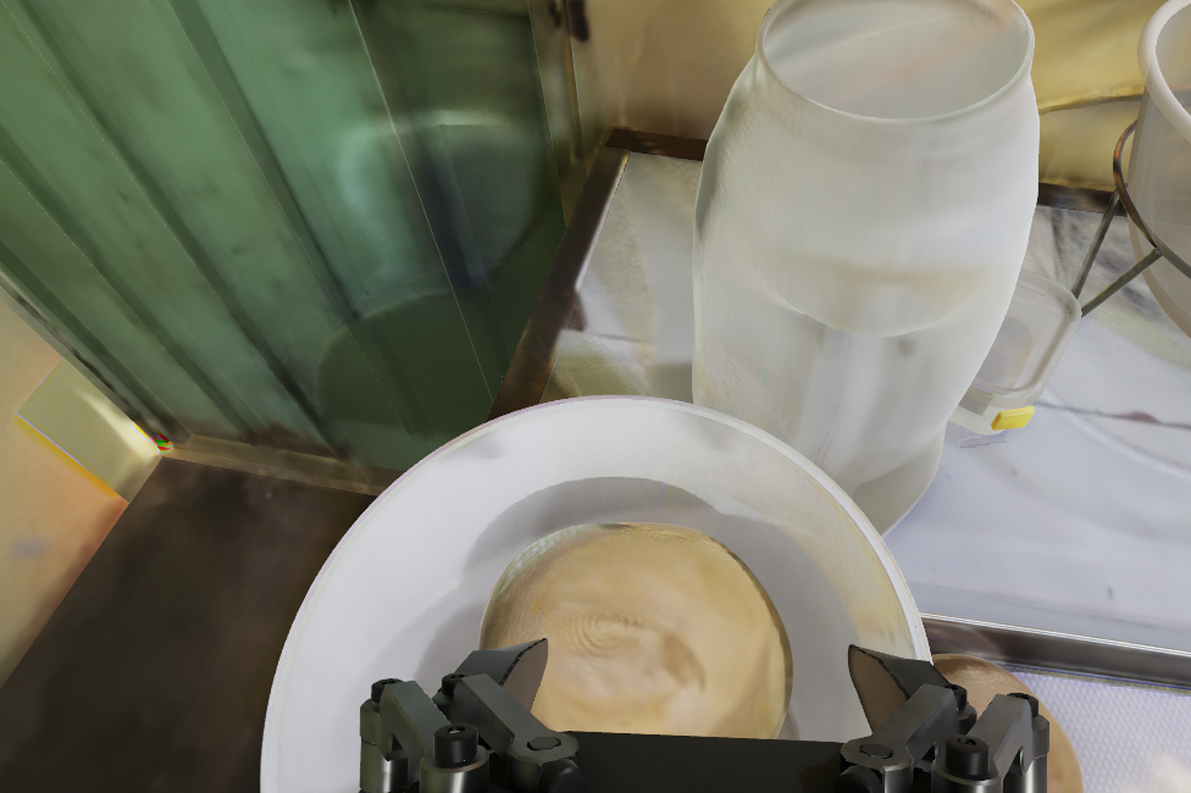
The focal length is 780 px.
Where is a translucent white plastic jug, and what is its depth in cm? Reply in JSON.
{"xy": [887, 137], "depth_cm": 25.8}
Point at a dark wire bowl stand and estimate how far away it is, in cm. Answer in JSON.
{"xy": [1125, 200], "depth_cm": 50.6}
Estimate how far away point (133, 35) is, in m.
0.802
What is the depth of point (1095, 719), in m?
0.414
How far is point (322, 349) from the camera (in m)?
1.230
